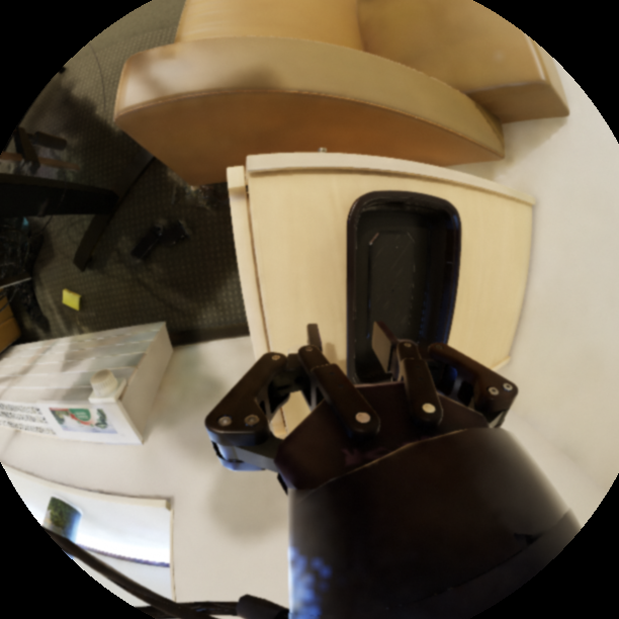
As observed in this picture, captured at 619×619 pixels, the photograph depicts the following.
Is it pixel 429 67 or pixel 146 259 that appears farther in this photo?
pixel 146 259

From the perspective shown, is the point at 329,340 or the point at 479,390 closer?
the point at 479,390

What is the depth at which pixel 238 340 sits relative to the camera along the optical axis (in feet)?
2.871

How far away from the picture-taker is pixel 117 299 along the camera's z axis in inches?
31.78

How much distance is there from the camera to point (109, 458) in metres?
0.333

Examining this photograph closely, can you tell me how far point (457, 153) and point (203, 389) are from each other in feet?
2.828

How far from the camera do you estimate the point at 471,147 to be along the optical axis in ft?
1.015

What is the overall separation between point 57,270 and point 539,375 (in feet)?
5.747

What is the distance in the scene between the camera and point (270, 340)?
25.6 cm

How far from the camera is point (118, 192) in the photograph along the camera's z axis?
0.611m

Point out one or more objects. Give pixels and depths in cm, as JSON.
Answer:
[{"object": "ribbed round knob", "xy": [102, 379], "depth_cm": 34.5}]

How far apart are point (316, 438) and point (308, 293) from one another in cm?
18.8

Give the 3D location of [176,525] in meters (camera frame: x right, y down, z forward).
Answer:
(-0.226, 0.364, 0.241)

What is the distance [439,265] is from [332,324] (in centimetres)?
15.2

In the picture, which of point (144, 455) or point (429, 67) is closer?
point (429, 67)

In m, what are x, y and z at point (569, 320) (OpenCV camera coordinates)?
(0.521, 0.022, 0.274)

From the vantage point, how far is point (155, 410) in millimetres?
507

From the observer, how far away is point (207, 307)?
93.8 centimetres
